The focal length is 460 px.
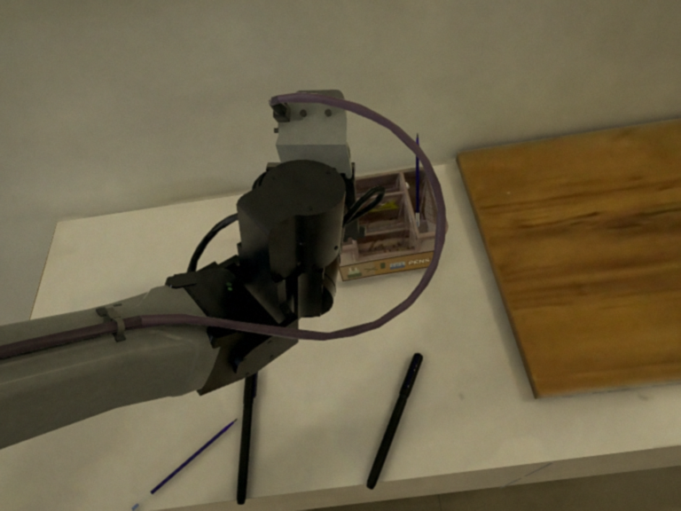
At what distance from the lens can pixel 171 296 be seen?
0.31 m

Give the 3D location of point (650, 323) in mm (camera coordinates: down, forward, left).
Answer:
(73, 497, -334)

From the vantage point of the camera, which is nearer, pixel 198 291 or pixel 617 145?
pixel 198 291

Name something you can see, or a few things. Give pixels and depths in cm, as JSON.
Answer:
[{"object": "ink refill", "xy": [136, 507], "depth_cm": 46.8}, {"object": "black pen", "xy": [239, 499], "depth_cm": 45.6}]

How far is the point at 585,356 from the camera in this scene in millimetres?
486

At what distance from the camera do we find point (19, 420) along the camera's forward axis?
22.6 centimetres

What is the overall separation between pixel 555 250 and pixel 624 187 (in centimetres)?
13.7

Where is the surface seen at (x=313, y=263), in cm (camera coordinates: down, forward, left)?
(0.5, 33.0, 1.9)

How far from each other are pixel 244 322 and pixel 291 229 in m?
0.07

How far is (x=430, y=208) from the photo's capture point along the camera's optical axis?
1.863 feet

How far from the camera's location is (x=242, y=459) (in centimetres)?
47.4

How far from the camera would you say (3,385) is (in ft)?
0.69

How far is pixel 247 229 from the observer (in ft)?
1.01

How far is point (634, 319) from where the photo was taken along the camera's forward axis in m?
0.50

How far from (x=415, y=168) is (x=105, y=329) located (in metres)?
0.40

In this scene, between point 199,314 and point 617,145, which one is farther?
point 617,145

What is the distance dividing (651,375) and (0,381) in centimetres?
54.3

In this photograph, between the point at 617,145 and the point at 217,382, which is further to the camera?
the point at 617,145
